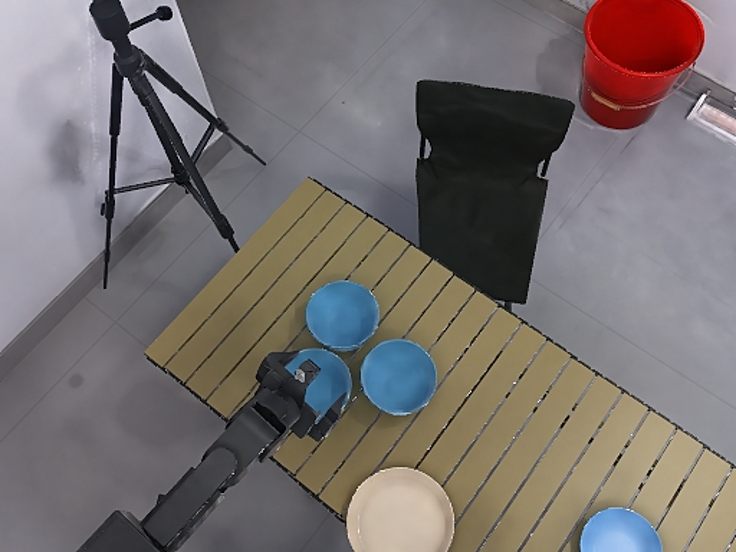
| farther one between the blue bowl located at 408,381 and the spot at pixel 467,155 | spot at pixel 467,155 |
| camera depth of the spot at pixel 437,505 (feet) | 4.4 |
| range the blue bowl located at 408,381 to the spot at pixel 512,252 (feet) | 1.6 |
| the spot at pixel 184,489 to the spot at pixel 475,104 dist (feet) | 3.4 |
